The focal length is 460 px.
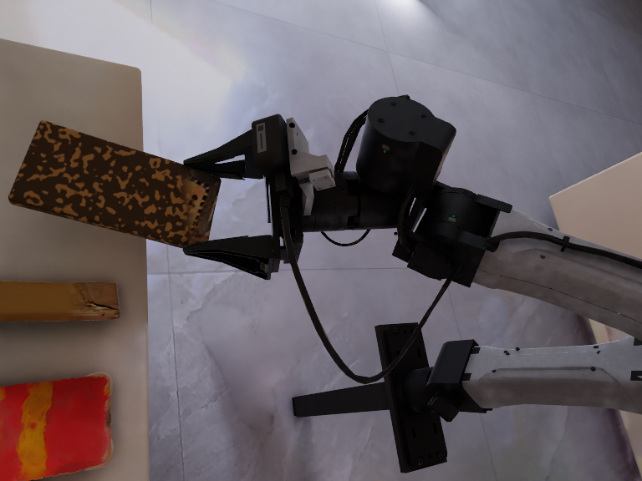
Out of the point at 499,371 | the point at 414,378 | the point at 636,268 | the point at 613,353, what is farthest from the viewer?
the point at 414,378

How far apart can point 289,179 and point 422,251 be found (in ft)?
0.43

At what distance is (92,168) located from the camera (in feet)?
1.27

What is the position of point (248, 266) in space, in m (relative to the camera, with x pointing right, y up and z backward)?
(-0.067, -0.024, -0.423)

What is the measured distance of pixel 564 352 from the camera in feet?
1.58

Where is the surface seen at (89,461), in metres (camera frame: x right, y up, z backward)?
(-0.182, -0.174, -0.360)

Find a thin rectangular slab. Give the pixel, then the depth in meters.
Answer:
(47, 299), 0.390 meters

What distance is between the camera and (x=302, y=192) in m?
0.40

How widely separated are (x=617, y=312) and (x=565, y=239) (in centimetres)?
7.1

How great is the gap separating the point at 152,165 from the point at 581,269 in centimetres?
37.5

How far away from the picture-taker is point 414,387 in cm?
65.0

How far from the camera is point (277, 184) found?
34.2 centimetres

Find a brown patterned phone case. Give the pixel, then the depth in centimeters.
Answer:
[155,199], 40.3 centimeters

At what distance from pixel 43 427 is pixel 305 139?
312mm

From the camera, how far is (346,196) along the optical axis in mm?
411

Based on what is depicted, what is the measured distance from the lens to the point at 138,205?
394mm

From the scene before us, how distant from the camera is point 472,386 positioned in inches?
21.28

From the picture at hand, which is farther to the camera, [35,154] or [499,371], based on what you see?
[499,371]

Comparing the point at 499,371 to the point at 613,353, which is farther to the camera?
the point at 499,371
